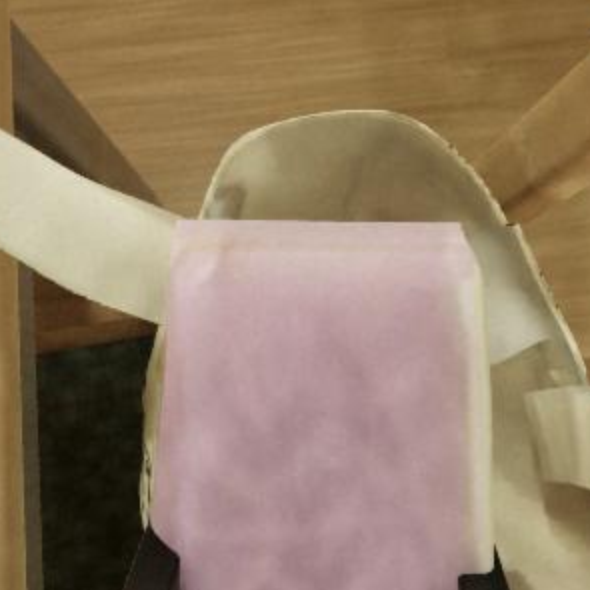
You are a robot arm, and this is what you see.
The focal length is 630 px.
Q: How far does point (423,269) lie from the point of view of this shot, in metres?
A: Looks like 0.098 metres.
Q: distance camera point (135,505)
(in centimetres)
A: It's roughly 54.1 centimetres from the lens.
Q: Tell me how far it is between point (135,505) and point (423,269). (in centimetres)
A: Close to 50.0 centimetres.
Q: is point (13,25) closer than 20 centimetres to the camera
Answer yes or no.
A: No.
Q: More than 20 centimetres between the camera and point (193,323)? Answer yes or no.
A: No.
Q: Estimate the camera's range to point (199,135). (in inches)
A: About 41.6 inches from the camera.
